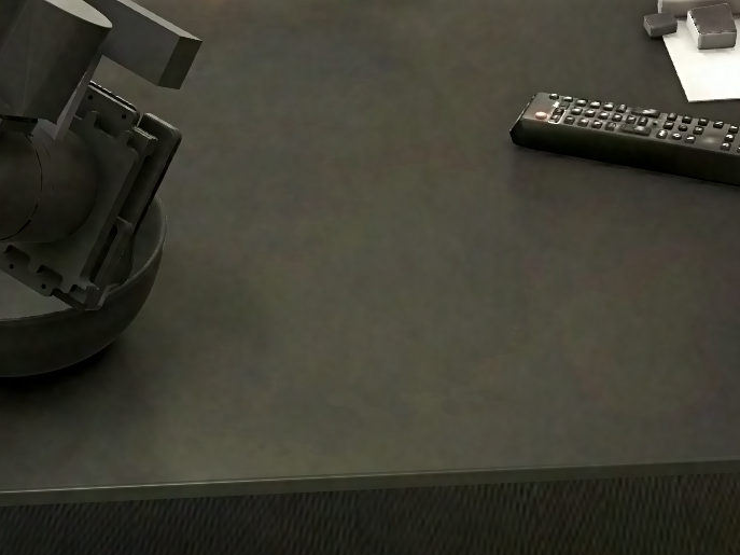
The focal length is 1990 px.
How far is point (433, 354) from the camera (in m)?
1.108
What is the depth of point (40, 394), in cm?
108.0
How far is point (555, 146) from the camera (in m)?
1.276
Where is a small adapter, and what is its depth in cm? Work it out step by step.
Location: (712, 33)
Edges: (689, 32), (734, 24)
Apparent size = √((734 − 689)² + (32 − 24)²) = 46 px
Physical size ≈ 3.2 cm
Depth = focal length × physical size / apparent size = 1990 × 3.2 / 46 = 138.4 cm
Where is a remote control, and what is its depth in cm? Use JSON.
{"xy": [715, 151], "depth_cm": 124.2}
